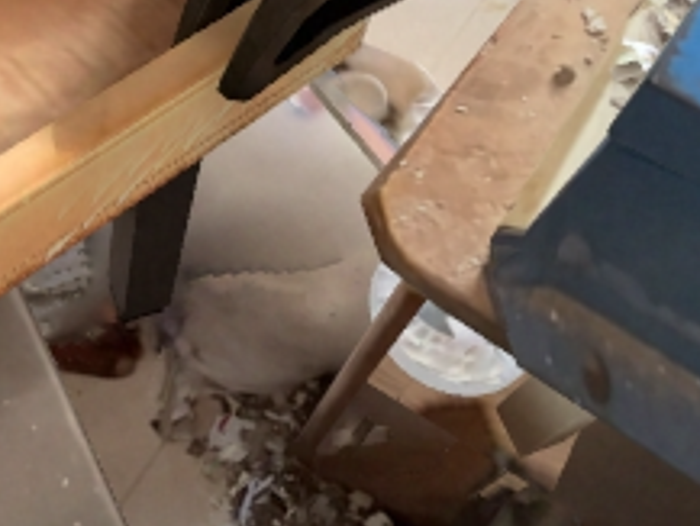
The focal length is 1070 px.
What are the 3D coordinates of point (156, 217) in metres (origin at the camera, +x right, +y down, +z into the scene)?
(-0.137, -0.032, 0.743)

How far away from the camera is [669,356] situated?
0.43 metres

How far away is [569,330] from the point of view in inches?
17.47

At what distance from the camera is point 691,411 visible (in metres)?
0.44

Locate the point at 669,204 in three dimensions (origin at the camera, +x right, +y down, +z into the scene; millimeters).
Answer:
(110, -21, 388)

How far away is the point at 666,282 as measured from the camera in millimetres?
408

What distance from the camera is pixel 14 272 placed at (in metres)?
0.27

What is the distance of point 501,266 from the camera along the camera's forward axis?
1.547ft

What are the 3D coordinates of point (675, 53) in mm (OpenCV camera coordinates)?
(104, -69, 355)

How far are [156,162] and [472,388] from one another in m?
0.56

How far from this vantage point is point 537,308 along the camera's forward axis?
0.45m

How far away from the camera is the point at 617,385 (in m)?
0.45

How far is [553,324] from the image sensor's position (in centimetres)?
44.6
